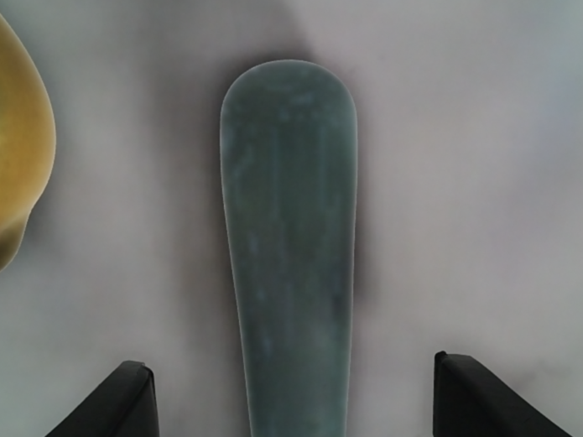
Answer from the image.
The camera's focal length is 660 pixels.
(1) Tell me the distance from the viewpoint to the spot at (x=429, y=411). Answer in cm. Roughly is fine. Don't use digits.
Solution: fourteen centimetres
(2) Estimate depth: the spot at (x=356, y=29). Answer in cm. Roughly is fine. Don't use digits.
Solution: twelve centimetres
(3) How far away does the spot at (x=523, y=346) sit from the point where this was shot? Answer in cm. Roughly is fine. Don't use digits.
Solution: fourteen centimetres
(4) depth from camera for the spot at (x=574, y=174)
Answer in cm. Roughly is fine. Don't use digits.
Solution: thirteen centimetres
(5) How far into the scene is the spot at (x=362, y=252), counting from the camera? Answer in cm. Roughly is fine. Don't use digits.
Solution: thirteen centimetres
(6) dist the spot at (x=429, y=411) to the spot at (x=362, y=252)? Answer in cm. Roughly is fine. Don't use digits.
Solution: four centimetres
